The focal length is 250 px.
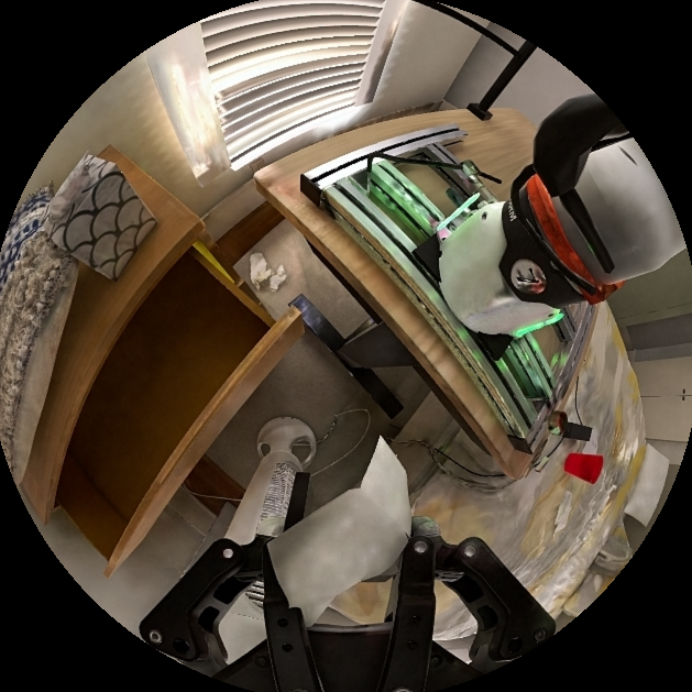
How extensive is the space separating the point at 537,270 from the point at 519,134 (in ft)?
2.671

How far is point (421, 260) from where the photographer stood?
10.20 inches

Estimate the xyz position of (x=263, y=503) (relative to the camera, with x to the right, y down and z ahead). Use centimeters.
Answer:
(-14.9, 28.4, 36.4)

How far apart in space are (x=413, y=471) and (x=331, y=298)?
0.767 metres

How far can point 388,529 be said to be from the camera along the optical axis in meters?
0.060

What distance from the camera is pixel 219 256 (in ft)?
1.328

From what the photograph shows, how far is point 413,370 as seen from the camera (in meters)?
1.102

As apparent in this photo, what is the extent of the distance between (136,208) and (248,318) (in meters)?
0.317

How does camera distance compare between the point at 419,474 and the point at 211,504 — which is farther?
the point at 211,504

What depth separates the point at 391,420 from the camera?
106.0cm

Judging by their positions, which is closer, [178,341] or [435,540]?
[435,540]

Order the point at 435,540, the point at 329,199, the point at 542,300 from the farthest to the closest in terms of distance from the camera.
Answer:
the point at 329,199, the point at 542,300, the point at 435,540

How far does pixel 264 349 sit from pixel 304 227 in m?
0.168

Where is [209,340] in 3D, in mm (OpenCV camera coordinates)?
(-289, -12, 467)

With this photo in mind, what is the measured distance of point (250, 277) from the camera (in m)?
1.021

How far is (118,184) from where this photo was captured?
0.490ft

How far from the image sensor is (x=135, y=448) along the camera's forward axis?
399 mm
